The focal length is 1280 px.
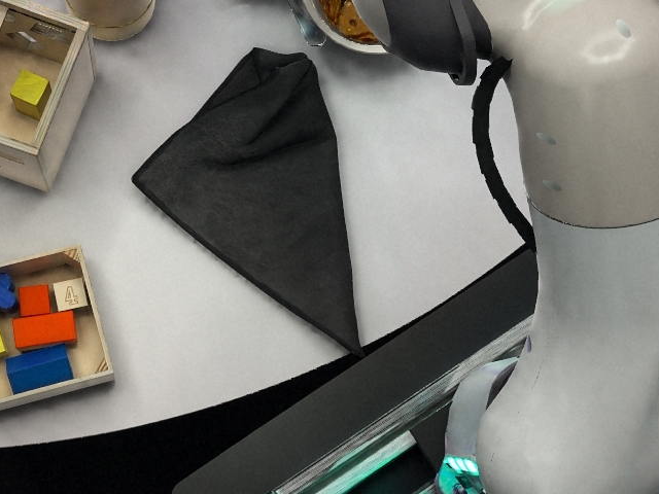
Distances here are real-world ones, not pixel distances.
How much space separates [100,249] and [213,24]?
0.892 feet

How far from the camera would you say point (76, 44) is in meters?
1.20

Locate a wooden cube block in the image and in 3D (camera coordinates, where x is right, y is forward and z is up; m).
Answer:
(74, 293), at (-0.250, 1.258, -0.046)

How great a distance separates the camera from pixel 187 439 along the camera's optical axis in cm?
200.5

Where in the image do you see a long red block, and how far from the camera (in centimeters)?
(27,340), 124.4 centimeters

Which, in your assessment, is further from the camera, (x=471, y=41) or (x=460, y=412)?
(x=460, y=412)

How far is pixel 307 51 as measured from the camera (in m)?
1.38

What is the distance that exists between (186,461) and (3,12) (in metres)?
0.97

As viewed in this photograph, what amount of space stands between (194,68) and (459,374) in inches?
17.21

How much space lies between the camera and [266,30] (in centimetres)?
137.3

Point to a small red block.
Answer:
(41, 300)

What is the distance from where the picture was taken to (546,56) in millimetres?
682

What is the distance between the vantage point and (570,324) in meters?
0.77

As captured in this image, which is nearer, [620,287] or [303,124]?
[620,287]

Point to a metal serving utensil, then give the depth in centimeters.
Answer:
(307, 30), 130.3 centimeters

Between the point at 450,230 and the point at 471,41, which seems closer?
the point at 471,41

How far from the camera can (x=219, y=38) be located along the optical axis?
1.36 meters

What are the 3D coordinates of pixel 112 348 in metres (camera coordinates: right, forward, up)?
(-0.218, 1.286, -0.102)

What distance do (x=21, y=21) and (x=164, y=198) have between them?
22.3 cm

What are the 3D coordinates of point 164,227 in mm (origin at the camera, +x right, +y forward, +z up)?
(-170, 1317, 20)

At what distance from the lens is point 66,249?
1.24 metres

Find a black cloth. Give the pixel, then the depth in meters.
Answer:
[261, 223], 1.323 meters
